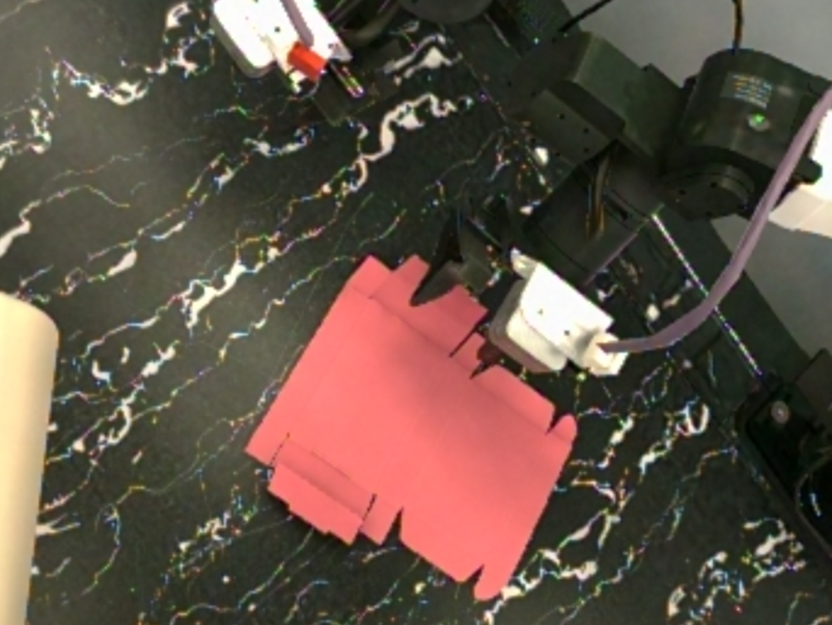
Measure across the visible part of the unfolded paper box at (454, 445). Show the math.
Physical span ≈ 22.8 cm
Edges: (304, 354), (547, 502)
Span in the image = √((547 - 304)² + (502 - 354)²) = 285 px
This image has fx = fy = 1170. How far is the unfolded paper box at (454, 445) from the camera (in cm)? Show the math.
Depth = focal length × physical span / span in the image = 1170 × 22.8 / 285 = 93.6 cm
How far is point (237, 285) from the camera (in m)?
0.849
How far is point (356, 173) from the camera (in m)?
0.913
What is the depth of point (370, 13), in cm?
66.1
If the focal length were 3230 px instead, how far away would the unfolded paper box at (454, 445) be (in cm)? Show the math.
Depth = focal length × physical span / span in the image = 3230 × 22.8 / 285 = 258.4 cm
